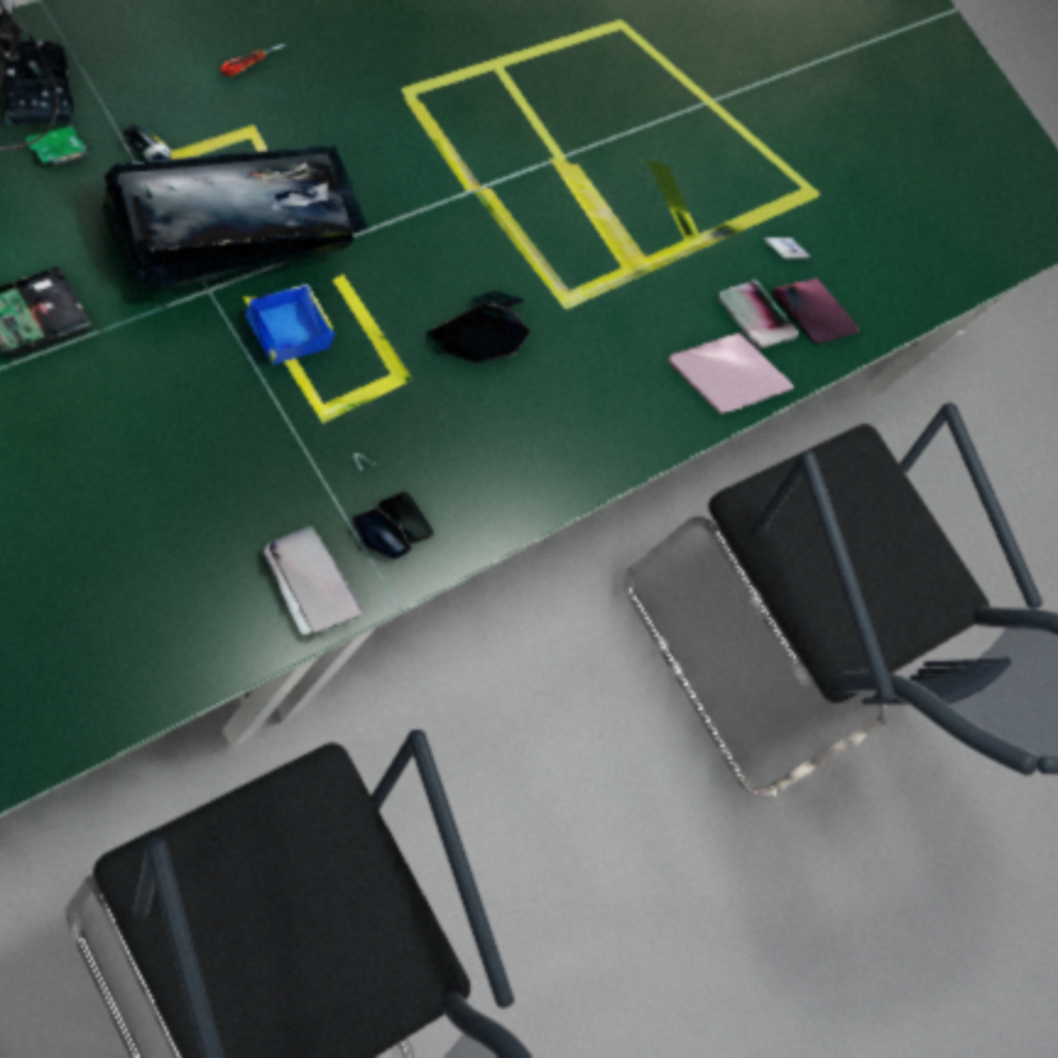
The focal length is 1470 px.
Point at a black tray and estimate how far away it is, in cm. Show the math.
Location: (180, 202)
Edges: (115, 208), (352, 188)
Size in the image = sqrt((352 - 115)^2 + (208 - 188)^2) = 238 px
Physical size ≈ 39.2 cm
Distance = focal length * physical size / size in the image = 1470 * 39.2 / 238 = 242.1 cm
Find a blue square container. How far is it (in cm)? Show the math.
Location: (302, 331)
Edges: (255, 334), (324, 313)
Size in the image = sqrt((324 - 255)^2 + (334 - 313)^2) = 72 px
Physical size ≈ 11.8 cm
Distance = focal length * physical size / size in the image = 1470 * 11.8 / 72 = 240.9 cm
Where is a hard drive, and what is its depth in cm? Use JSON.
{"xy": [50, 314], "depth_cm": 221.3}
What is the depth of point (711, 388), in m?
2.566
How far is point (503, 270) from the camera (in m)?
2.539
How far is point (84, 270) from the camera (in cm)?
228.6
